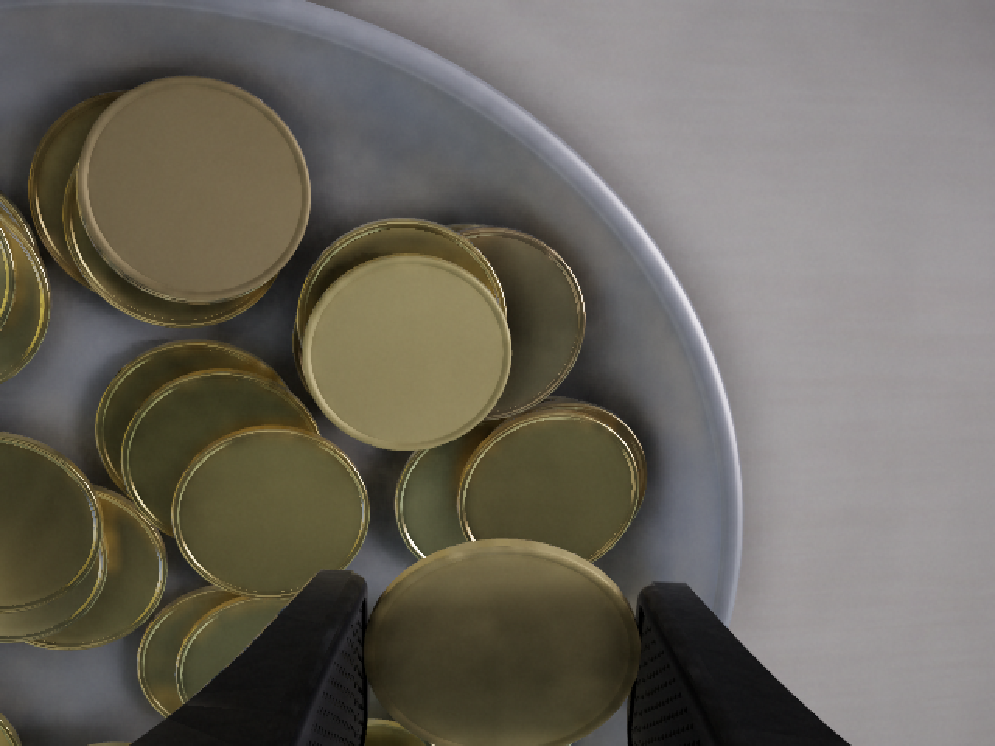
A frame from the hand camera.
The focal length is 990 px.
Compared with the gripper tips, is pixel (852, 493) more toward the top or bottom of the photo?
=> Top.
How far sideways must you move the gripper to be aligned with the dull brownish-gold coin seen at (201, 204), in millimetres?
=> Left: 45 mm.
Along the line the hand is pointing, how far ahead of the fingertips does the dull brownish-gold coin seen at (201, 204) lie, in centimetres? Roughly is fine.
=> Roughly 4 cm.
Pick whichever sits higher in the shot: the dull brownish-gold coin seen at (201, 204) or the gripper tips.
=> The dull brownish-gold coin seen at (201, 204).
